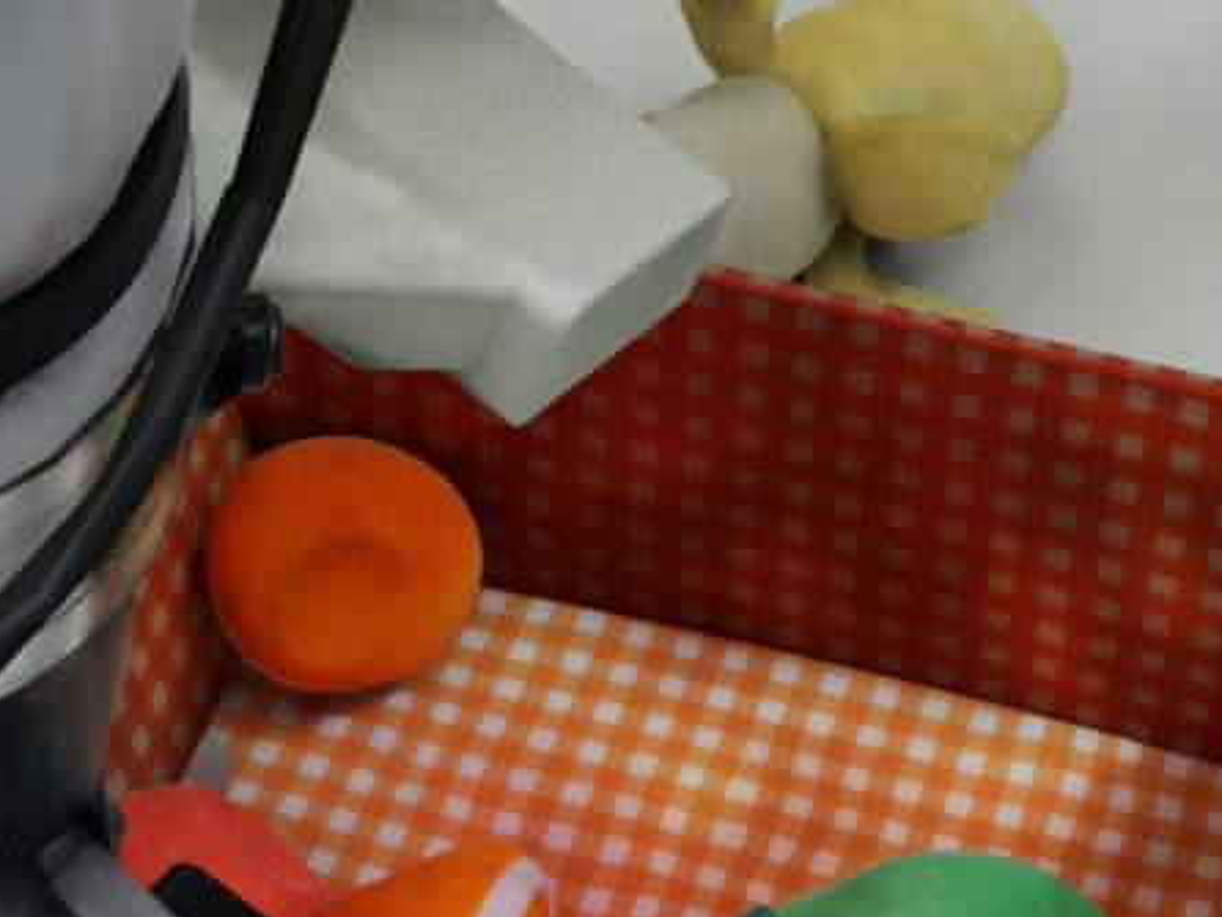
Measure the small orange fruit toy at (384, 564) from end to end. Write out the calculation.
Actual size ≈ 5.4 cm
Endpoints: (206, 564), (482, 564)
Apparent size = 482 - 206 = 276 px
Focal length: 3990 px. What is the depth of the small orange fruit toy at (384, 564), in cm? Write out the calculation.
Distance = focal length * actual size / apparent size = 3990 * 5.4 / 276 = 78.1 cm
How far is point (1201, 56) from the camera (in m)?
0.921
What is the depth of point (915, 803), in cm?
79.4
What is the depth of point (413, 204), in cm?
47.0
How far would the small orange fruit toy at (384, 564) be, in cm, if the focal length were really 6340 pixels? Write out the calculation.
Distance = focal length * actual size / apparent size = 6340 * 5.4 / 276 = 124.0 cm
